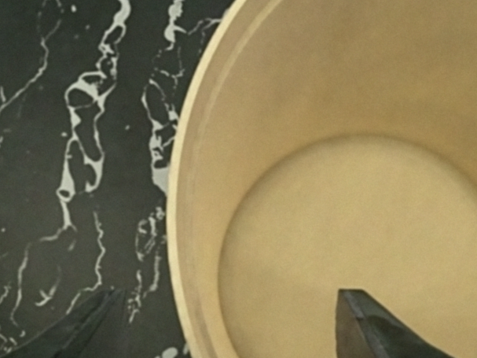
Input: What's the approach-axis offset to the point at (277, 272) from the fingertips? Measure in centimetres. Number only.
Output: 18.7
Input: How far must the arm move sideways so the gripper is aligned with the point at (277, 272)? Measure in centimetres. Number only. Use signs: + is right.
Output: 1.9
